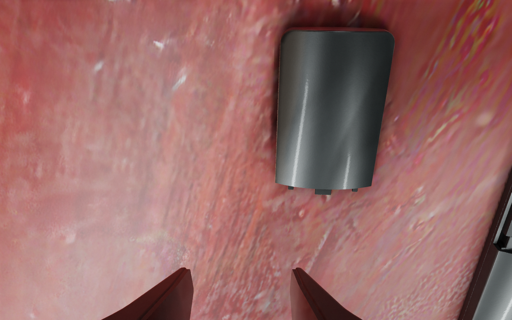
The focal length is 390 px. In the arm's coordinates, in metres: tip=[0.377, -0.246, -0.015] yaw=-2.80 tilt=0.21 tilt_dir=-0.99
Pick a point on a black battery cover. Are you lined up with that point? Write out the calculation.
Black battery cover: pixel (318, 129)
Where the gripper would land: (250, 195)
Error right in the image: about 0.024 m
Error up in the image: about 0.033 m
Image right, in the arm's axes = (cos(yaw), sin(yaw)) = (cos(-2.80), sin(-2.80)) = (-0.942, -0.335)
Image up, in the arm's axes = (-sin(yaw), cos(yaw)) = (0.335, -0.942)
Move = error right * image right + error up * image up = 0.024 * (-0.942, -0.335) + 0.033 * (0.335, -0.942) = (-0.012, -0.039) m
Target = tip + move = (0.377, -0.246) + (-0.012, -0.039) = (0.365, -0.285) m
Distance to move = sqrt((-0.012)^2 + (-0.039)^2) = 0.041 m
Lined up (within 0.02 m)? 0.041 >= 0.02, so no
